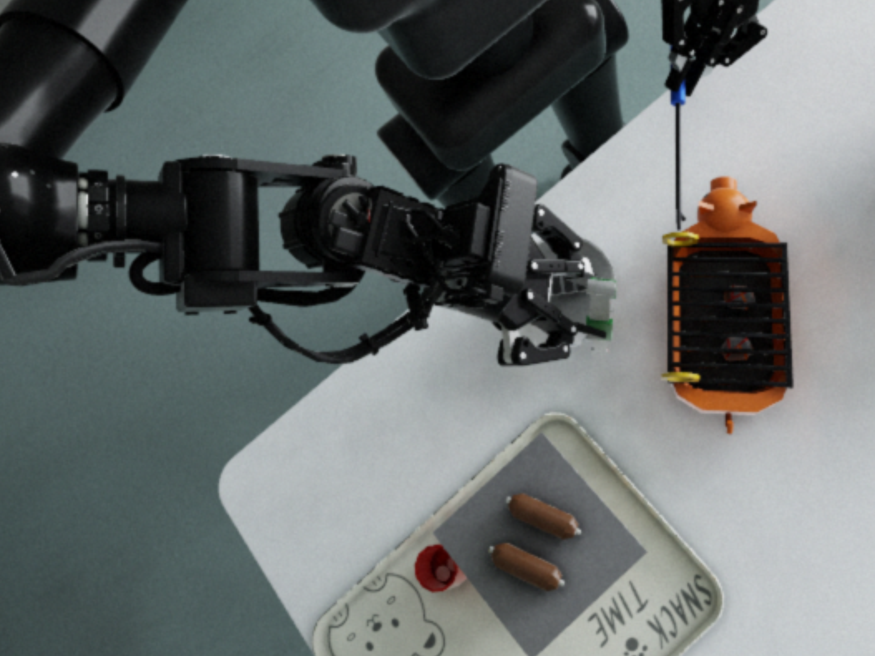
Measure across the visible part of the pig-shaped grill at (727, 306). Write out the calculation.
True span ~ 27.4 cm
Opposite edges: (727, 176), (727, 433)
Span in the image = 433 - 176 = 257 px
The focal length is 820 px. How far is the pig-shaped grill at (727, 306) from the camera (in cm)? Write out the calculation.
Depth = focal length * true span / span in the image = 820 * 27.4 / 257 = 87.4 cm
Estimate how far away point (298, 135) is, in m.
1.97
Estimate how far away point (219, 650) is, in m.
1.65
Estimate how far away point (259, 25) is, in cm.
209.3
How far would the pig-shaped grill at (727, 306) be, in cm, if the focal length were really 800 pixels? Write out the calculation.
Depth = focal length * true span / span in the image = 800 * 27.4 / 257 = 85.3 cm
